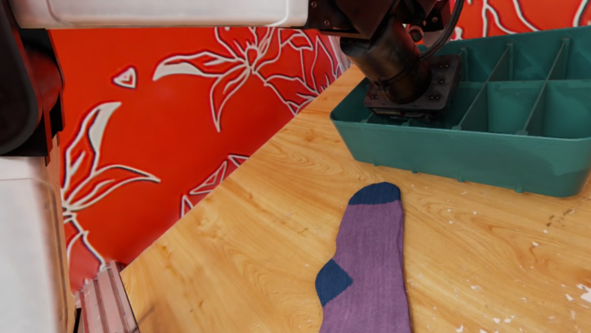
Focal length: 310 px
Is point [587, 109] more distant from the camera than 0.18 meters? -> yep
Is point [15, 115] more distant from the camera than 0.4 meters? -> nope
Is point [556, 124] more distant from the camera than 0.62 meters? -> nope
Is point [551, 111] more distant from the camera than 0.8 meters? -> nope
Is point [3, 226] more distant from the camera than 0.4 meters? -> nope
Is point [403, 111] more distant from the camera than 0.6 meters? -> nope
